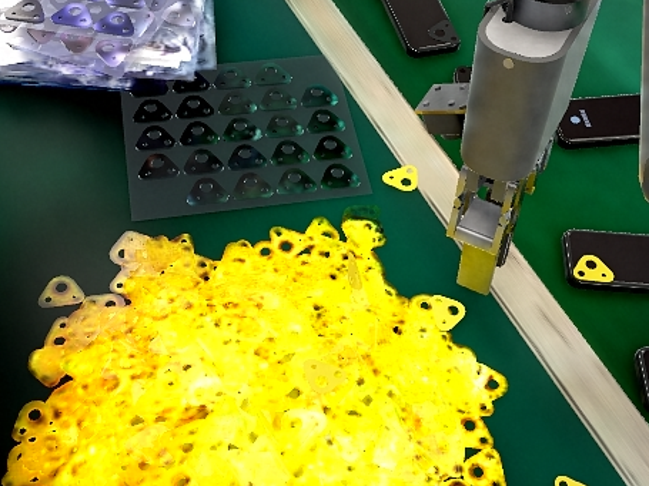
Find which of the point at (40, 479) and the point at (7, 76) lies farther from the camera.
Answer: It's the point at (7, 76).
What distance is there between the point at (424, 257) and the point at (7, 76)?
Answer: Close to 13.2 in.
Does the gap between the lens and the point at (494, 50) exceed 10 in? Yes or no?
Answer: Yes.
